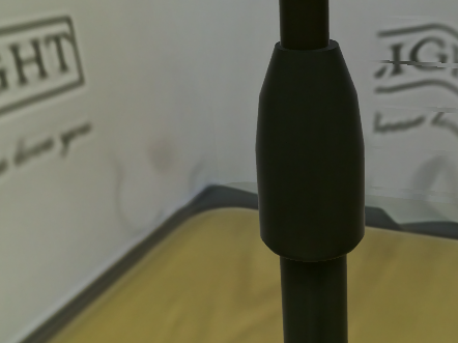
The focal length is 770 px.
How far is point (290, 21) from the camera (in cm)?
15.7
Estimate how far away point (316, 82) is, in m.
0.157
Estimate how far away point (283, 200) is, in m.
0.163
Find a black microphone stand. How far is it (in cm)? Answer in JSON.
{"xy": [293, 212], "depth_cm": 16.3}
